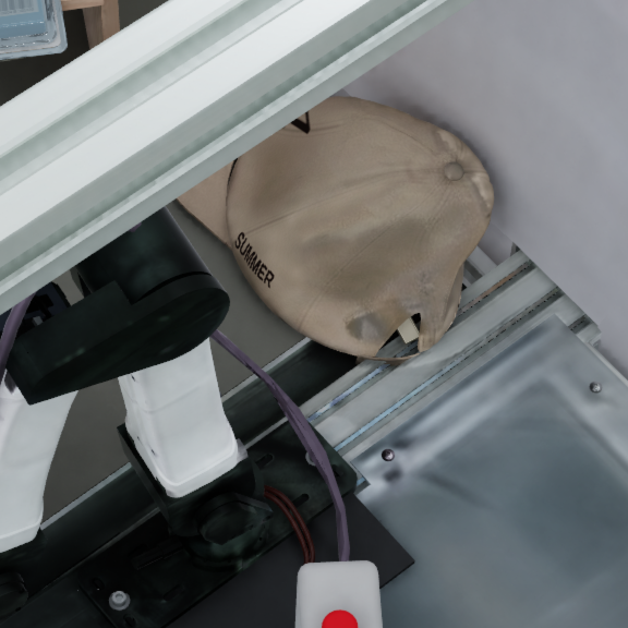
**Tell me the distance from the camera to the beige baseball cap at 302,208. (in feet)**
Measured from the camera, the beige baseball cap at 302,208 is 6.2 feet away.

**Which one is more in the foreground, the spot at pixel 176,149 or the spot at pixel 14,370?**
The spot at pixel 176,149 and the spot at pixel 14,370 differ in depth, and the closer of them is the spot at pixel 176,149.

**How far is the spot at pixel 24,71 from me, looking through this camera? (in feet)**
From the viewpoint of this photo, the spot at pixel 24,71 is 6.6 feet away.

